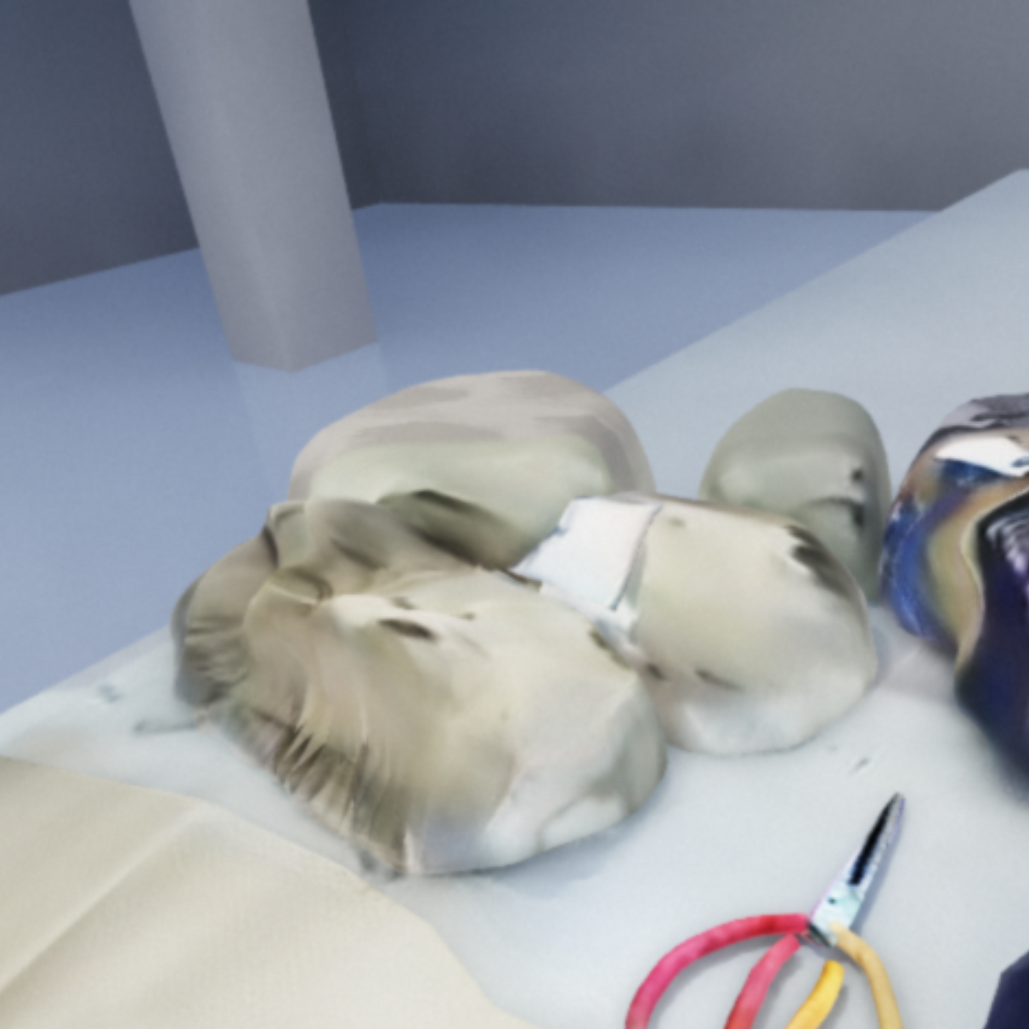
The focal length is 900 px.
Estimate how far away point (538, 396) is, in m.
0.722
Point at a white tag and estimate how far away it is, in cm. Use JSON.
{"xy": [569, 558], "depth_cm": 57.1}
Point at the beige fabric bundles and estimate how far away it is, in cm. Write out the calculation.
Position in the image: (279, 646)
Endpoints: (331, 829), (495, 569)
Size in the image = sqrt((495 - 331)^2 + (829 - 569)^2) = 307 px
Real size ≈ 18.4 cm
Depth = focal length * real size / size in the image = 900 * 18.4 / 307 = 53.9 cm
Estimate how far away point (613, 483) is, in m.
0.652
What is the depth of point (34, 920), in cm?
46.7
